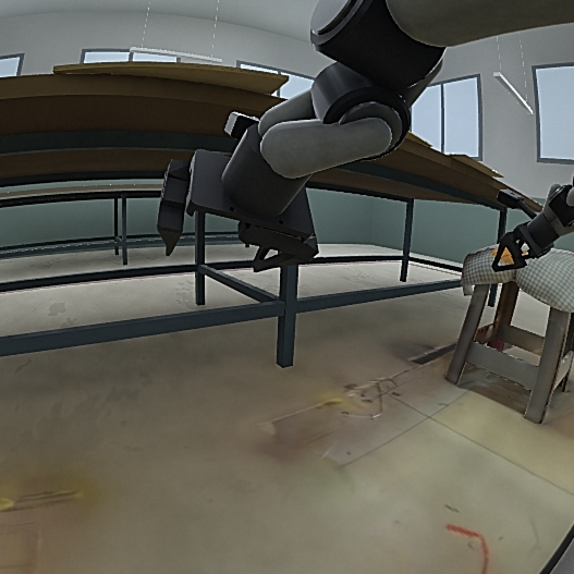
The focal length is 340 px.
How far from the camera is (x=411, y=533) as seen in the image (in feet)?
1.45

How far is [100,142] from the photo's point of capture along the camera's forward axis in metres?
0.64

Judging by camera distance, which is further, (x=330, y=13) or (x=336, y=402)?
(x=336, y=402)

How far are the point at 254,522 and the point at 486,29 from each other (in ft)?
2.11

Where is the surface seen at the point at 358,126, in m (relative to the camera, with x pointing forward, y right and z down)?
(0.178, 0.041, -0.092)

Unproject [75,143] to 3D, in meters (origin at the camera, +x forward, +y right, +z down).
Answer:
(0.606, -0.466, -0.327)

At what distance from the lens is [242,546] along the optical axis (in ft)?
1.37

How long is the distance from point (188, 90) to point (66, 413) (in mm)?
790

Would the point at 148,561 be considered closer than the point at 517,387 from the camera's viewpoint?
Yes

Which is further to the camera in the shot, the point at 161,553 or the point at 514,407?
the point at 514,407

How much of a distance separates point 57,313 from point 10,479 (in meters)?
1.21

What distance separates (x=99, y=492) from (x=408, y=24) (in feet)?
2.41

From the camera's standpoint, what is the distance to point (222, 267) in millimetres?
1750

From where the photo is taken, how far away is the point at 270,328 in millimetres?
1432

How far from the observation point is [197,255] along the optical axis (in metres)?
1.65

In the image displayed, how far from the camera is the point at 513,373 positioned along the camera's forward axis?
80.8 centimetres

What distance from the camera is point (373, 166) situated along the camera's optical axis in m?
1.11

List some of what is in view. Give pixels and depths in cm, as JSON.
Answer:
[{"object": "grey plastic stool", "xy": [549, 369], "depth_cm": 71.1}]
